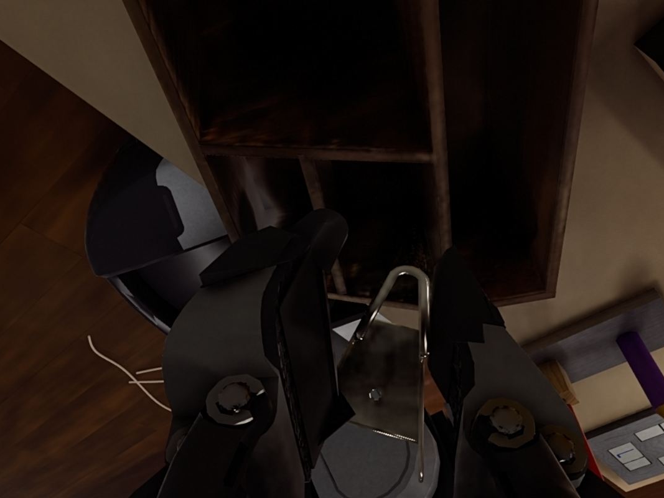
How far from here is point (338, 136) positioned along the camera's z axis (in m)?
0.221

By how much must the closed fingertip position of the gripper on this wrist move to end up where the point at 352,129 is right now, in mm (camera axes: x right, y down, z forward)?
(-5, -59, 91)

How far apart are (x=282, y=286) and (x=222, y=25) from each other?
222 millimetres

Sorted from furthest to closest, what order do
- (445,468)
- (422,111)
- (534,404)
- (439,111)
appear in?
(445,468), (422,111), (439,111), (534,404)

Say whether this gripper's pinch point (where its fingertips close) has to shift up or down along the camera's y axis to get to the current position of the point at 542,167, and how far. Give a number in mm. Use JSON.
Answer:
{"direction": "up", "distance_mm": 43}

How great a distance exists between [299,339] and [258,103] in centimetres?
18.7

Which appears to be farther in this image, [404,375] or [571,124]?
[571,124]

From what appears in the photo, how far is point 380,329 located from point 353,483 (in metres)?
0.437

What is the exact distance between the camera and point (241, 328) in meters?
0.085

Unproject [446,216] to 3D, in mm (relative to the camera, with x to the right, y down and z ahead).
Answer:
(50, -14, 219)

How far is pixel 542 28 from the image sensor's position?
0.199m

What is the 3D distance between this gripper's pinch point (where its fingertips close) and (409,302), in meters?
0.142

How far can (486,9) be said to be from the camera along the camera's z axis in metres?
0.269

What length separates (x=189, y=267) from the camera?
1107 millimetres

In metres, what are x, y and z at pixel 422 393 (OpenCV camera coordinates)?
(0.026, 0.041, 0.144)

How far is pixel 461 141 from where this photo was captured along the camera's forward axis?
323 millimetres

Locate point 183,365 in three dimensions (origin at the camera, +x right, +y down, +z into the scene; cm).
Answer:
(-2.5, 1.9, 8.7)

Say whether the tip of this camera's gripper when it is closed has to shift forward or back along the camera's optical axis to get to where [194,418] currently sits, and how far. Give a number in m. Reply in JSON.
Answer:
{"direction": "back", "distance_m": 0.039}

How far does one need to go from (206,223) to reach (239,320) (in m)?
0.807

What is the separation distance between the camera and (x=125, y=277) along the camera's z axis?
1.060 meters

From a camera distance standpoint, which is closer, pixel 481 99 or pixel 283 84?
pixel 283 84

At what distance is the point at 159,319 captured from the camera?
1139 millimetres

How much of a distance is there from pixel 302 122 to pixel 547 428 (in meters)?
0.182

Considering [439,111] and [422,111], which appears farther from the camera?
[422,111]

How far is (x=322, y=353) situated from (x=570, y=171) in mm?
146

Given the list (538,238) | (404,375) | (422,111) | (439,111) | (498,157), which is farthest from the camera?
(498,157)

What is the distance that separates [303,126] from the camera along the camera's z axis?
0.234 m
